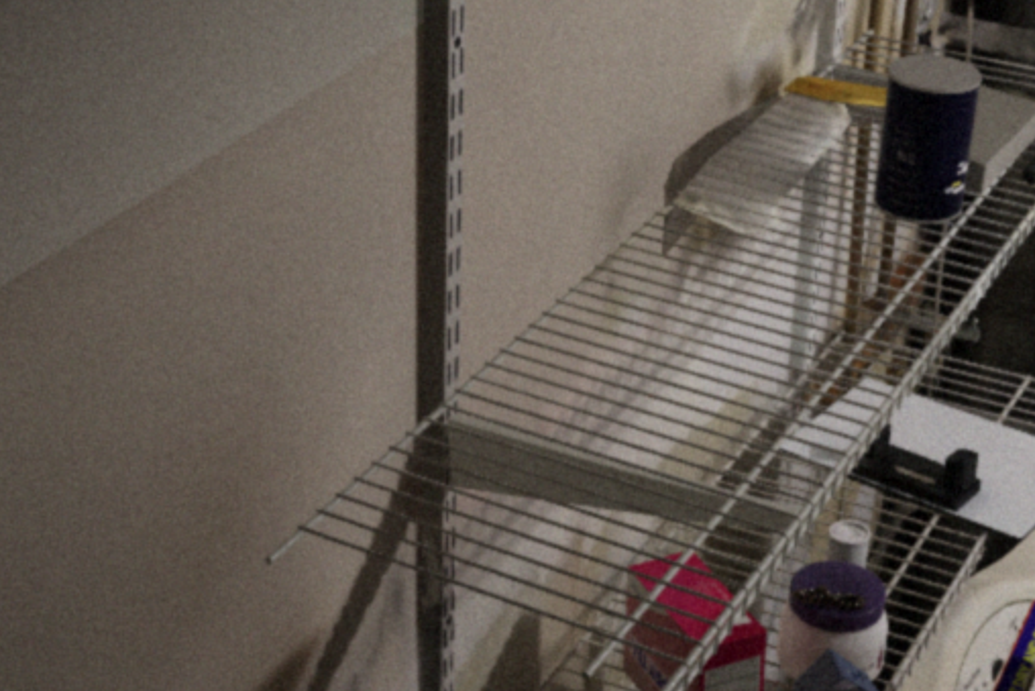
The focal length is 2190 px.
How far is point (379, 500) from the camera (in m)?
1.712
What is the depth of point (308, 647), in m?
1.664
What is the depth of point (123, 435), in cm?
135.1
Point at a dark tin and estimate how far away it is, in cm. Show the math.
Position in the image: (923, 133)
Endpoints: (916, 224), (937, 55)
Span in the image = sqrt((937 - 916)^2 + (224 - 55)^2) = 170 px
Physical span ≈ 15.6 cm
Depth = focal length * physical span / span in the image = 2190 * 15.6 / 170 = 201.0 cm
